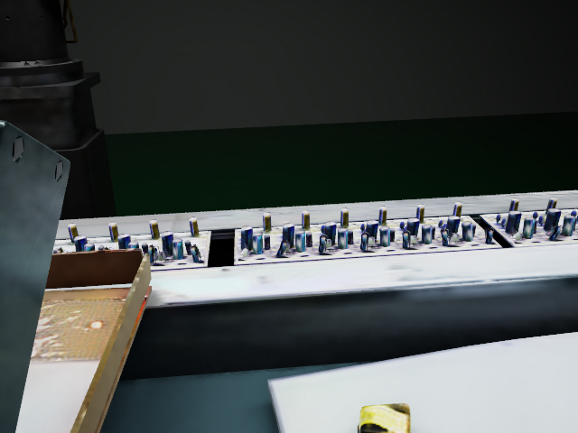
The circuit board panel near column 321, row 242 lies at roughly 44.2 centimetres from the camera.
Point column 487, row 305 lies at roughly 39.7 centimetres from the camera.
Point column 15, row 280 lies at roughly 12.2 centimetres from the camera.
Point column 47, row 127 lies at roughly 74.2 centimetres from the camera.
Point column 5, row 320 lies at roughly 12.0 centimetres from the camera.
